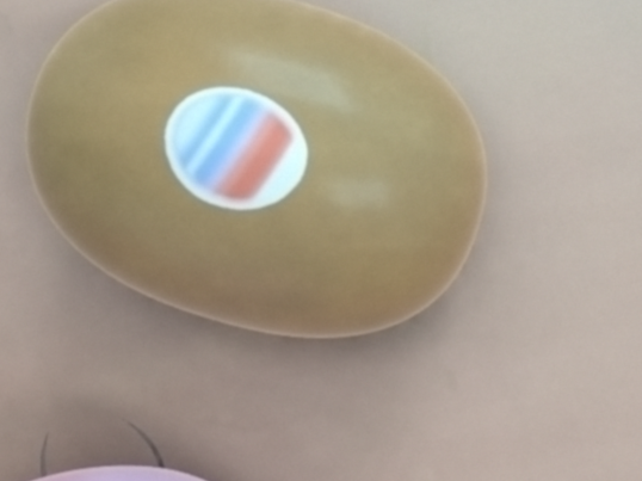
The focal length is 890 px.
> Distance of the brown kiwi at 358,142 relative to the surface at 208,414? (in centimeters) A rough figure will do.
7 cm.
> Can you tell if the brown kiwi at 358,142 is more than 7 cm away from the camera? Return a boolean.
True
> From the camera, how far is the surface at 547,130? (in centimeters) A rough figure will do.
18 cm.
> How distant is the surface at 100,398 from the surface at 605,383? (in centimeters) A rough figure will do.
10 cm.
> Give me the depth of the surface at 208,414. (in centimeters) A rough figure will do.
18 cm.
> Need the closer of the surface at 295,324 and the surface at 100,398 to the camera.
The surface at 295,324.
